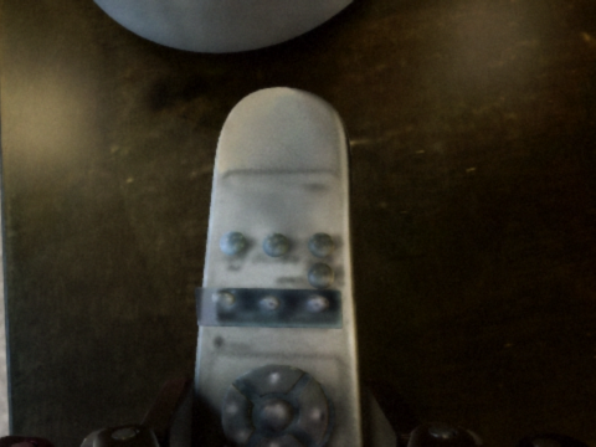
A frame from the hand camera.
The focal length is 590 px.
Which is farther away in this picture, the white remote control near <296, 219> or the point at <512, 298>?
the point at <512, 298>
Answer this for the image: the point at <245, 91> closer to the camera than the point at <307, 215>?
no
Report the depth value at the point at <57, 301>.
approx. 0.239 metres
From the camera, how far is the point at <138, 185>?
approx. 0.246 metres
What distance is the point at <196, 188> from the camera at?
approx. 0.244 metres
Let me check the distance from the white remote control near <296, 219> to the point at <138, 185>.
approx. 0.108 metres
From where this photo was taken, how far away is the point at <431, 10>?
approx. 0.252 metres
